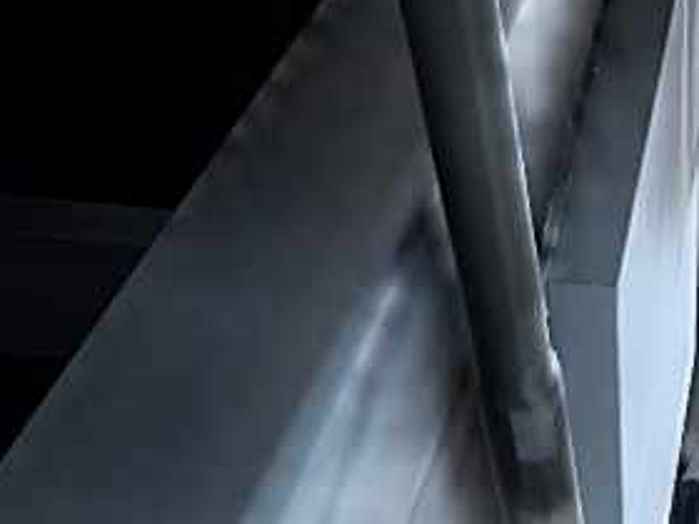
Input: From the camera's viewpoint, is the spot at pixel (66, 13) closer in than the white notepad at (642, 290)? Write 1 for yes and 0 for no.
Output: 0
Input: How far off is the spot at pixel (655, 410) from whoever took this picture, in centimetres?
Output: 33.0 centimetres.
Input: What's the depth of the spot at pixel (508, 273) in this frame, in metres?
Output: 0.199 metres.
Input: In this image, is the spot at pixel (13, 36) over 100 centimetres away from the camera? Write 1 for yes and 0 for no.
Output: 0
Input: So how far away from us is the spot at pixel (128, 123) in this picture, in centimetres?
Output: 79.2 centimetres.
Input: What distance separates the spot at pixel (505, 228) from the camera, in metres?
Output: 0.192 metres.
